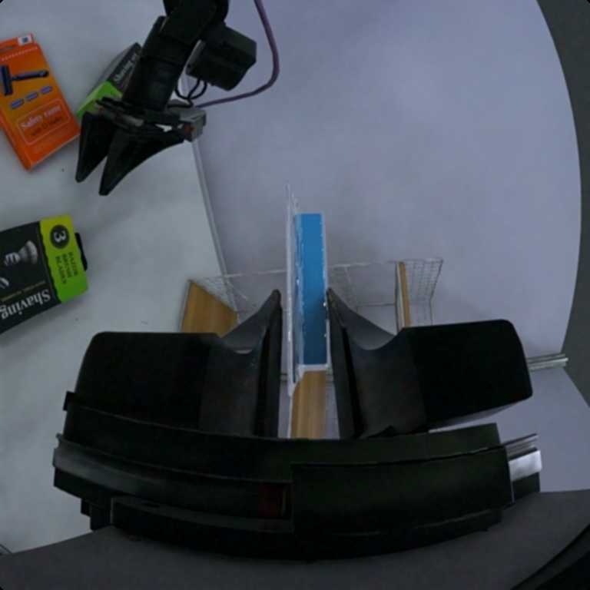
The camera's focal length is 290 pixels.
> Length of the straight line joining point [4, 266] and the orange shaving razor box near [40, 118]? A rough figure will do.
about 0.20m
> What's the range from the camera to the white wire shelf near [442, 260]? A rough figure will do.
about 0.42m
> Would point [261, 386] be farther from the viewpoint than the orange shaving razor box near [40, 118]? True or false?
false
